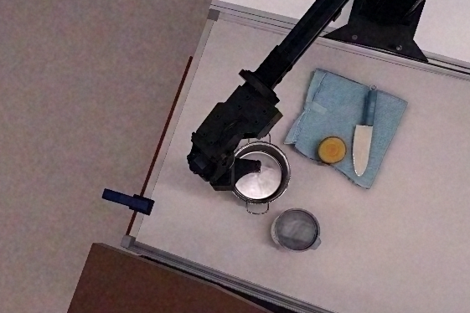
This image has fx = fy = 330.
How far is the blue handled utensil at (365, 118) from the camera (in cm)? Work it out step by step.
True size ~ 14.8 cm
Opposite edges: (357, 175), (370, 85)
Size in pixels = sqrt((370 - 357)**2 + (175 - 85)**2) = 91 px
Depth = focal length * true size / size in pixels = 330 * 14.8 / 91 = 53.7 cm
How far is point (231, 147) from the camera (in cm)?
35.0
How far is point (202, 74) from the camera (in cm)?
58.6
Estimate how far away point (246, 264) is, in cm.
54.1
